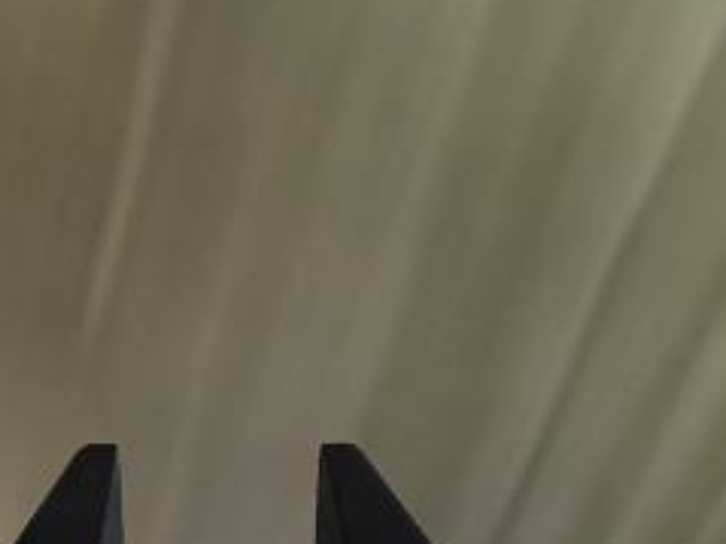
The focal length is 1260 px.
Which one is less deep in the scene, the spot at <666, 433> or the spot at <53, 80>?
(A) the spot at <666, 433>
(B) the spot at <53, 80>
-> B
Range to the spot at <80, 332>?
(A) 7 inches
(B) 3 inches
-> A
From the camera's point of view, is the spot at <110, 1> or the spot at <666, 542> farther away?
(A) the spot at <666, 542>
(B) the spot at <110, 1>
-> A
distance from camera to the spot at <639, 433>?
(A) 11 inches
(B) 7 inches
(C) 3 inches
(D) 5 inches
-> B
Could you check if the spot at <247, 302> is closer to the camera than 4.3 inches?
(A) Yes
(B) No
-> B
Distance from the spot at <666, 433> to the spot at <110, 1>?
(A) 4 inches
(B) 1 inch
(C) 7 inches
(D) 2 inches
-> A
